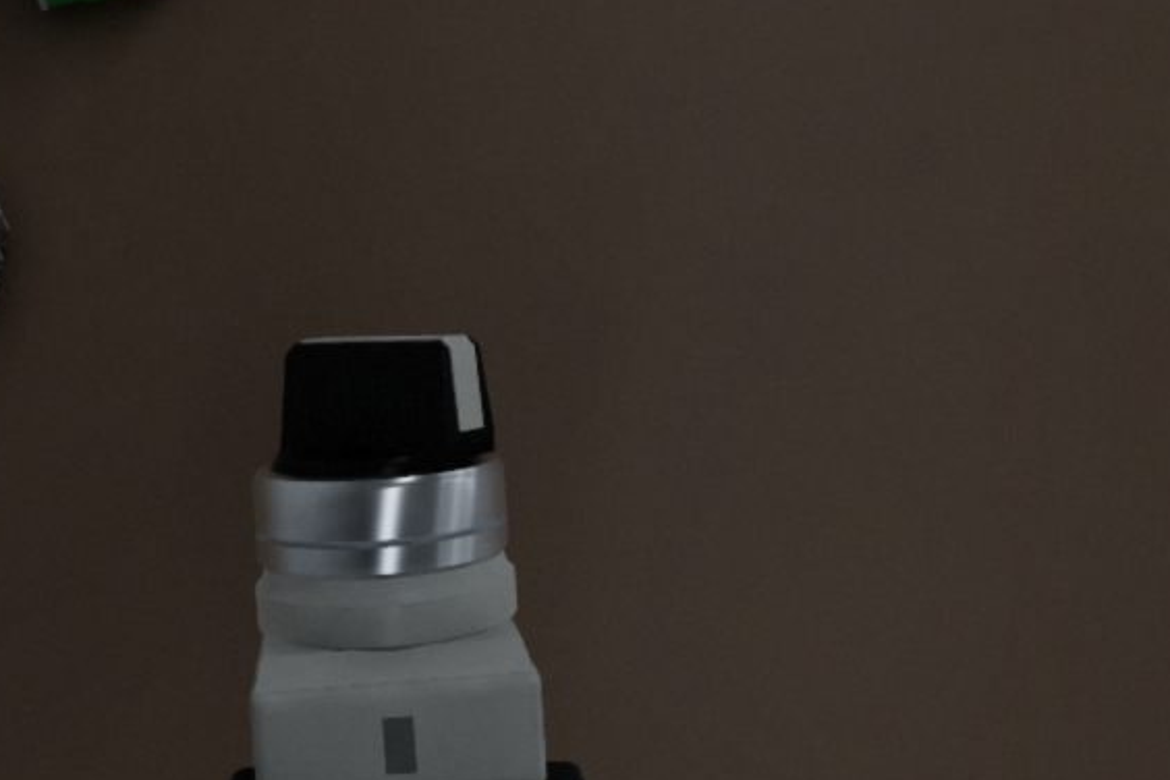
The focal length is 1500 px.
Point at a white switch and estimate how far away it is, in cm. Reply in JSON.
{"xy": [357, 590], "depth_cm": 15.8}
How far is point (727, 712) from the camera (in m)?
0.311
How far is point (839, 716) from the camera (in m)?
0.311
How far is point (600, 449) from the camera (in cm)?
33.2
